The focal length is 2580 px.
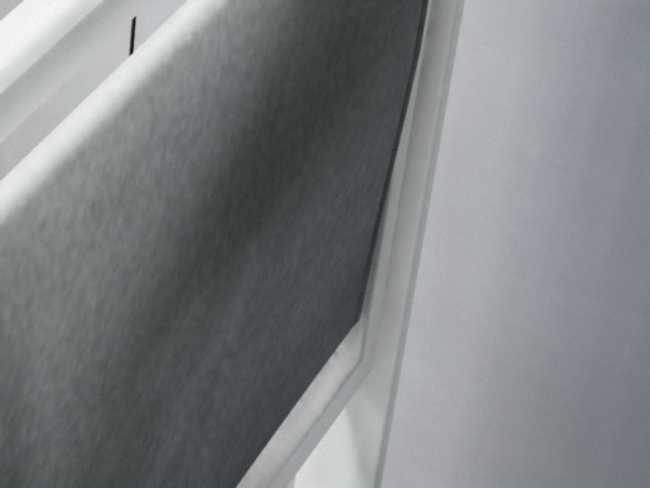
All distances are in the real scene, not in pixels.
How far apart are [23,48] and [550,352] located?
25.19 inches

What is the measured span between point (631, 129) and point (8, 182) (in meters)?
0.527

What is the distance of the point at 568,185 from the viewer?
1297 millimetres

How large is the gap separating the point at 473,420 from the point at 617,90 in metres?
0.234

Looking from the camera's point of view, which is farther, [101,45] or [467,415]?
[467,415]

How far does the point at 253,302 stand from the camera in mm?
1034

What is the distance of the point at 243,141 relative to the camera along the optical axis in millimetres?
955

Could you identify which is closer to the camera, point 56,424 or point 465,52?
point 56,424

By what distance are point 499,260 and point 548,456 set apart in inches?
4.85

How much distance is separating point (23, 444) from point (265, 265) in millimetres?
208

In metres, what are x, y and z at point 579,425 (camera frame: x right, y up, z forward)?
(0.135, -0.097, 1.375)

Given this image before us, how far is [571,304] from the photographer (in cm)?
133.5

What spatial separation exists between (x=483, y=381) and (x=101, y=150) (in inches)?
22.72

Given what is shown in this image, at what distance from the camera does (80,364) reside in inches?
34.24

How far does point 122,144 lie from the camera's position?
0.855m

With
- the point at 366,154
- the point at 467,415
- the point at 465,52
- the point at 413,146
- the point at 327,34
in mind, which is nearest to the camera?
the point at 327,34

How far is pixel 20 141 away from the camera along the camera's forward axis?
1433 millimetres

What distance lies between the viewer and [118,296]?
88.3 centimetres

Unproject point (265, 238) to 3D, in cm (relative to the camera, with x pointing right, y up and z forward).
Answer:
(-2.3, 0.2, 101.4)

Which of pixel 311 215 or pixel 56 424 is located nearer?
pixel 56 424

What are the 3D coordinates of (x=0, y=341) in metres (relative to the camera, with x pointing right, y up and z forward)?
(-0.101, -0.031, 0.806)

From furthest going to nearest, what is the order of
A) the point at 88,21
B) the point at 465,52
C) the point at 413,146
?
the point at 465,52 > the point at 413,146 > the point at 88,21

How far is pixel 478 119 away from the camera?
1.299 m
